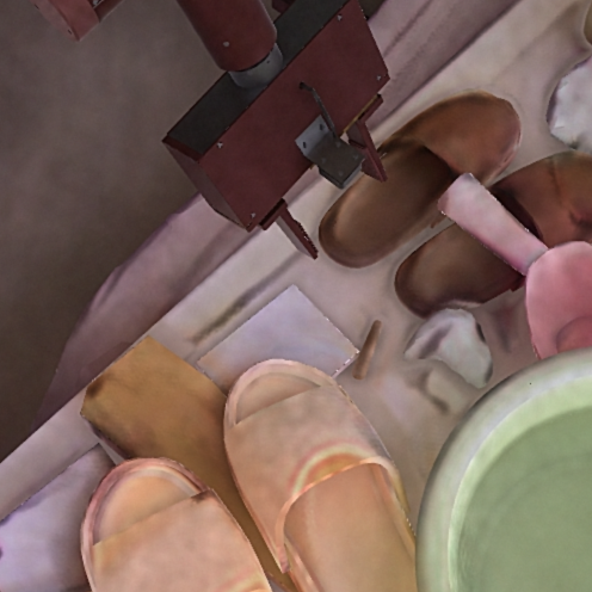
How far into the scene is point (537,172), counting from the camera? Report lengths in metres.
Roughly 0.947 metres from the viewpoint.
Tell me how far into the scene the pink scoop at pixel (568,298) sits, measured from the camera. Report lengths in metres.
Close to 0.912 metres.
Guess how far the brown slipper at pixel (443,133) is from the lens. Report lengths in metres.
Maybe 0.960 metres.
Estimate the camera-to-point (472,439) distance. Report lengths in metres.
Looks like 0.754 metres.
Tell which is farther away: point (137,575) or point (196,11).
Point (137,575) is further.
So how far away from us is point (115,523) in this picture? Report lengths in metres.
The camera is 0.748 metres from point (115,523).
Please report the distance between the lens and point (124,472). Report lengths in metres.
Maybe 0.755 metres.
